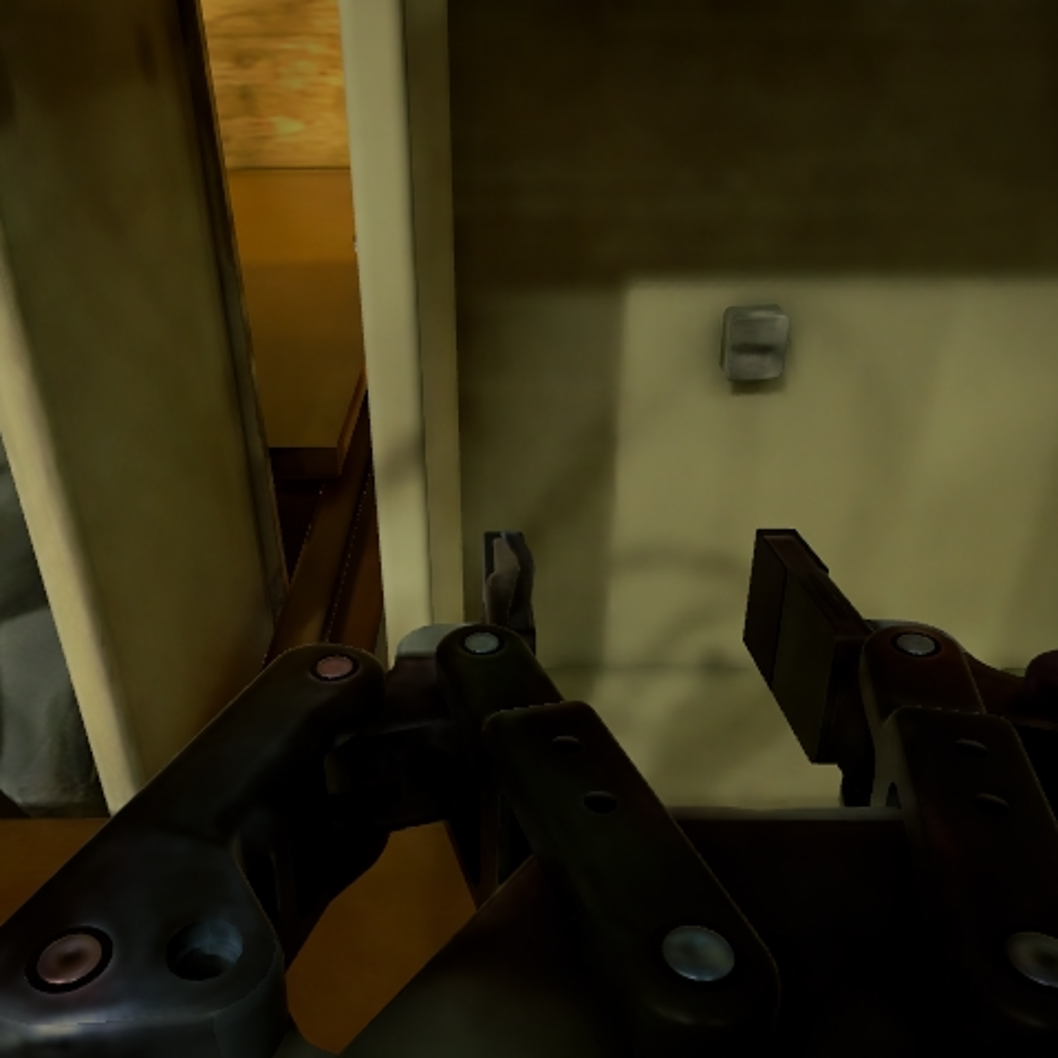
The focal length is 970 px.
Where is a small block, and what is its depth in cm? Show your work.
Position in the image: (759, 358)
Endpoints: (751, 381), (758, 304)
Size in pixels = √((758 - 751)² + (381 - 304)²) = 77 px
Actual size ≈ 2.9 cm
Distance = focal length · actual size / size in pixels = 970 · 2.9 / 77 = 36.5 cm
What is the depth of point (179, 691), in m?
0.310
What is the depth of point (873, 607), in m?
0.448
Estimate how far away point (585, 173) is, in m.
0.356
